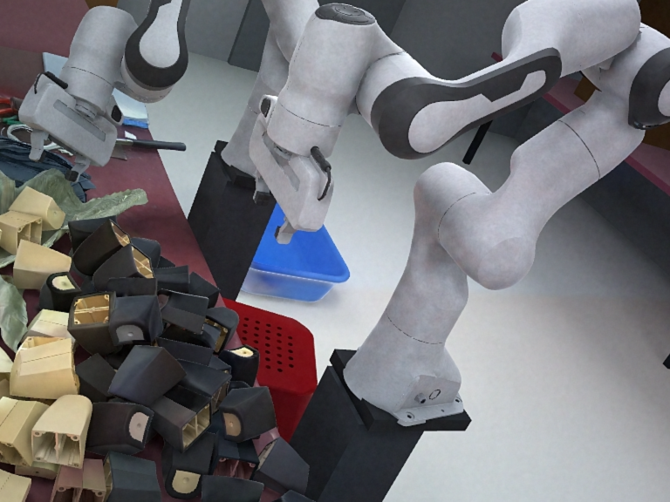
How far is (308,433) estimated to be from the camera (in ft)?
4.667

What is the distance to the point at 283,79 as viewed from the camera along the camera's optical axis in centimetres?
180.3

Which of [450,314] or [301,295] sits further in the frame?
[301,295]

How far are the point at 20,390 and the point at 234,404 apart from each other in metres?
0.258

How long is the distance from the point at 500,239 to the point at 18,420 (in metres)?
0.650

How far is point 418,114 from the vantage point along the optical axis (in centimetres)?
92.0

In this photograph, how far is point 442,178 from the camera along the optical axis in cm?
123.5

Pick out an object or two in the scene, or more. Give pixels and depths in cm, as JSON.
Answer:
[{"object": "beige tapered block", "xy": [35, 200], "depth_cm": 133.7}]

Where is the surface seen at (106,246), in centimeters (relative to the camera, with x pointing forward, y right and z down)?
(120.3, -33.5, -0.7)

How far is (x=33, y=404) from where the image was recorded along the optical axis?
0.931 metres

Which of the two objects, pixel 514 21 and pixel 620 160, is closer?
pixel 514 21

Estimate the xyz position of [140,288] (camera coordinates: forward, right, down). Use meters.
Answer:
(1.150, -0.273, 0.052)

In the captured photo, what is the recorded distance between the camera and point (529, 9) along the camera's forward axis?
1037 millimetres

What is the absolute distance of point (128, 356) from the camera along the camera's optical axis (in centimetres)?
103.2

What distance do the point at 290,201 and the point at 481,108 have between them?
0.258 metres

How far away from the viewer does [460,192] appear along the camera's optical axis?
1.200 meters

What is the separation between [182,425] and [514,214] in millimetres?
534

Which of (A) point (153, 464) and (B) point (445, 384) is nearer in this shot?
(A) point (153, 464)
